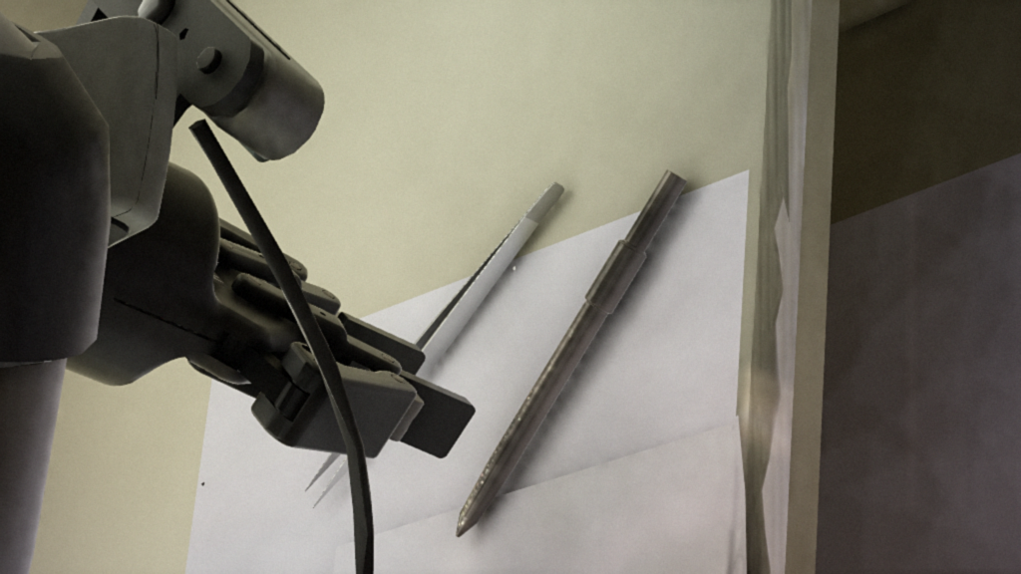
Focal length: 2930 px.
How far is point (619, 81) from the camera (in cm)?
107.5
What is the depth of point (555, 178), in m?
1.082
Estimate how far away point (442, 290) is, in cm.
111.0
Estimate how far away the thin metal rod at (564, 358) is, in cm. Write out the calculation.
True size ≈ 15.0 cm
Opposite edges: (456, 536), (677, 174)
Size in pixels = √((677 − 456)² + (536 − 174)²) = 424 px
Distance = focal length × true size ÷ size in pixels = 2930 × 15.0 ÷ 424 = 103.7 cm
